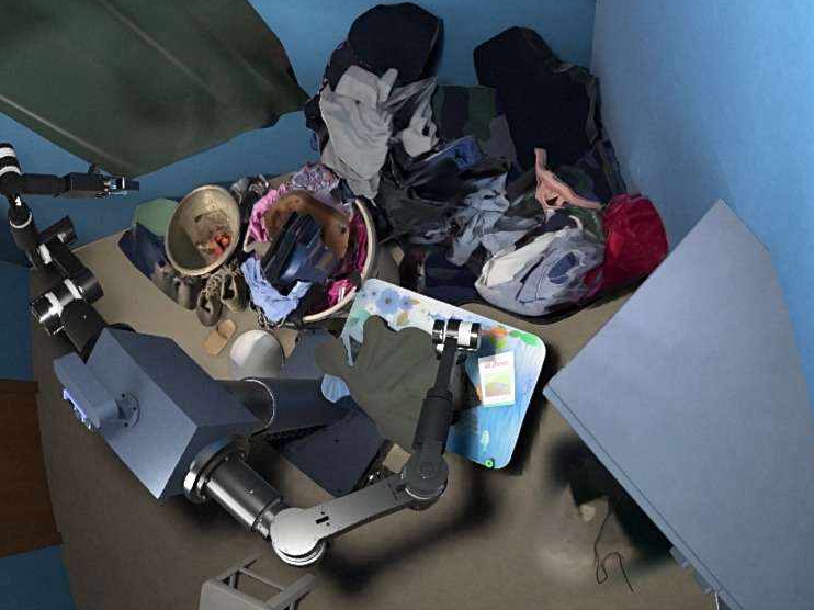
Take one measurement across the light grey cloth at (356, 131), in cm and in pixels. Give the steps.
Real size ~ 17.7 cm
Edge pixels: (329, 133), (392, 130)
Size in pixels = sqrt((392 - 329)**2 + (133 - 130)**2) = 63 px
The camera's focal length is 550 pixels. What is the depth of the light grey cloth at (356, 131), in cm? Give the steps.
Distance from the camera = focal length * real size / size in pixels = 550 * 17.7 / 63 = 154.5 cm
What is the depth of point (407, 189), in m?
1.619
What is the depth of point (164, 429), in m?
0.852
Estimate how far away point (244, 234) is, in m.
2.279
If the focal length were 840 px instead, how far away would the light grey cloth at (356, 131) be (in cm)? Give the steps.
Distance from the camera = focal length * real size / size in pixels = 840 * 17.7 / 63 = 236.0 cm
